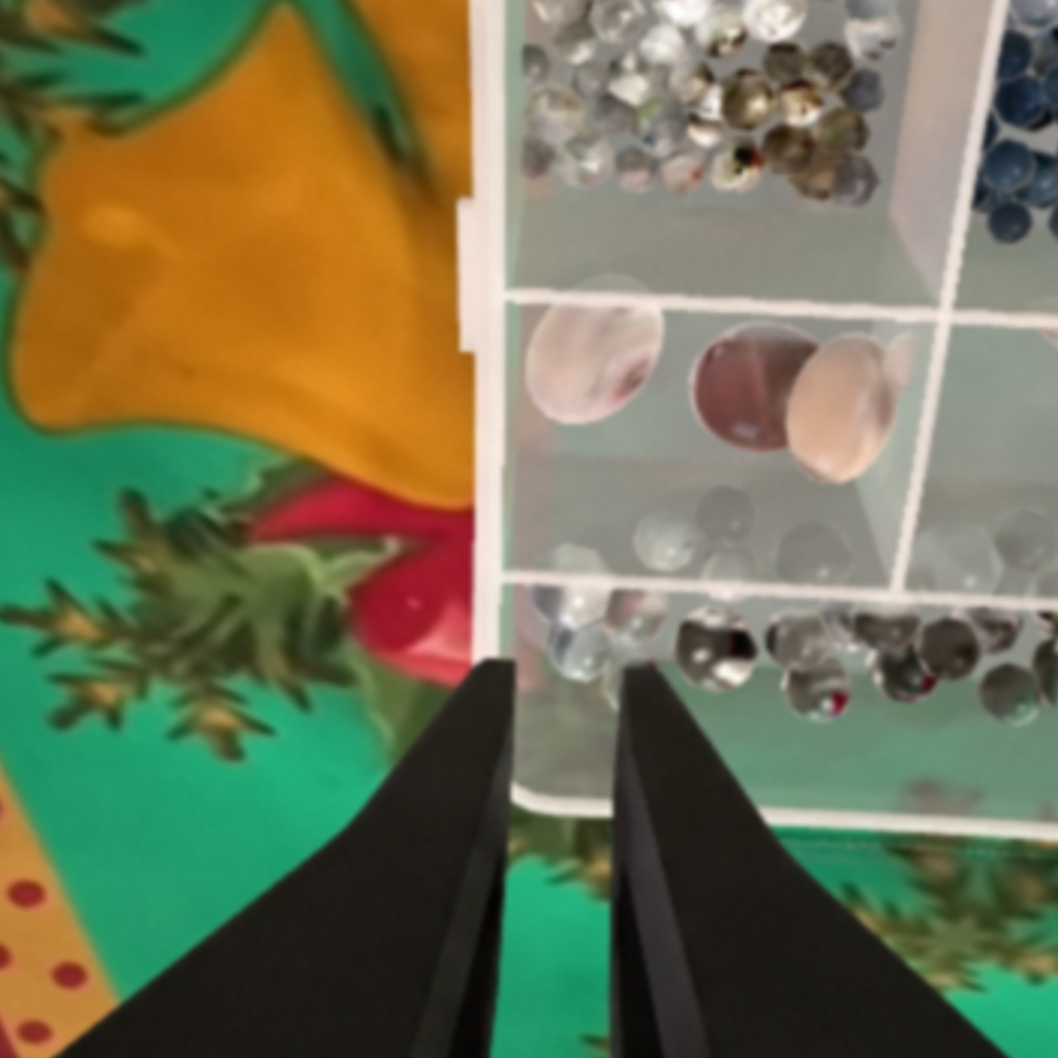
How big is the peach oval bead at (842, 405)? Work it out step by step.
Actual size ≈ 1.7 cm
Endpoints: (816, 480), (868, 337)
Size in pixels = √((868 - 816)² + (480 - 337)²) = 152 px
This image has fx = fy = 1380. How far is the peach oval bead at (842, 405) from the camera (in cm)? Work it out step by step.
Distance = focal length · actual size / size in pixels = 1380 · 1.7 / 152 = 15.4 cm
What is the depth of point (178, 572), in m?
0.19
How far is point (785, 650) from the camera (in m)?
0.17
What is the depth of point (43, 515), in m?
0.18
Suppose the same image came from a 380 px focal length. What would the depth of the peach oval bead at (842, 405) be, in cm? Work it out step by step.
Distance = focal length · actual size / size in pixels = 380 · 1.7 / 152 = 4.2 cm
